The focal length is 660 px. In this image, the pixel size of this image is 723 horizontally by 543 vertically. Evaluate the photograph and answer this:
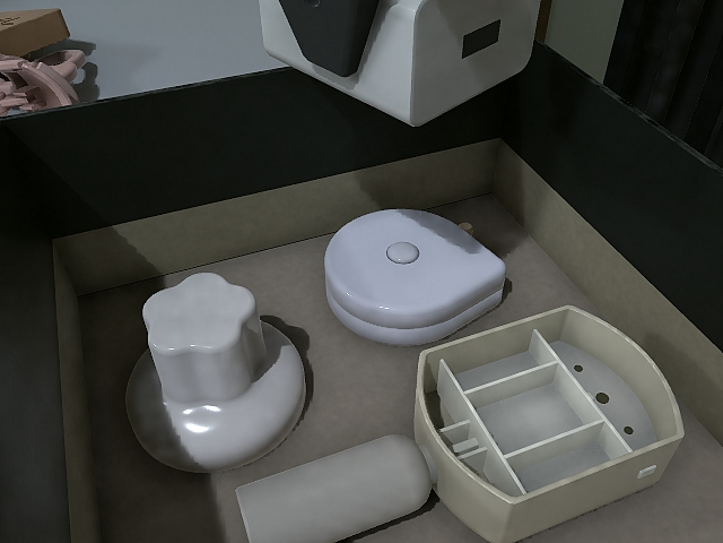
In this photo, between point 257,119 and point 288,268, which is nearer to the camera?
point 257,119

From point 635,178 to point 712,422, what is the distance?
7.0cm

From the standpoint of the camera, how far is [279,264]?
0.770 feet

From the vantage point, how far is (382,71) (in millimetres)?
136

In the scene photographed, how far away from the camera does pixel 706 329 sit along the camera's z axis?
0.567 ft

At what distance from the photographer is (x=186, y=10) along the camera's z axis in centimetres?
41.4

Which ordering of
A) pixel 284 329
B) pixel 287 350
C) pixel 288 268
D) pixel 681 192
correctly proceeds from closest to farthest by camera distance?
1. pixel 681 192
2. pixel 287 350
3. pixel 284 329
4. pixel 288 268

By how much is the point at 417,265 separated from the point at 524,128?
0.066m

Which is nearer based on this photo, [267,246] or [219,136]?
[219,136]

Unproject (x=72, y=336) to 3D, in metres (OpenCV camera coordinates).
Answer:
(-0.086, 0.019, 0.196)

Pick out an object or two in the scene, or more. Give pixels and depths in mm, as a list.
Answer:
- white round-based knob (181, 389): 167 mm
- white tape measure (392, 303): 196 mm
- cream plastic holder (511, 401): 175 mm

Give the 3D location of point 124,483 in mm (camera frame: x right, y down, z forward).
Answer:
(-62, 55, 172)

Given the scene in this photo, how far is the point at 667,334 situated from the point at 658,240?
0.090 feet

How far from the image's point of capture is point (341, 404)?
0.190 m

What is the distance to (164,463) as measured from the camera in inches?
6.89

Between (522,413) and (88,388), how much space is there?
0.125 metres

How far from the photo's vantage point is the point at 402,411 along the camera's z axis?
18.8cm

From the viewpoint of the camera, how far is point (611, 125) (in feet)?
0.615
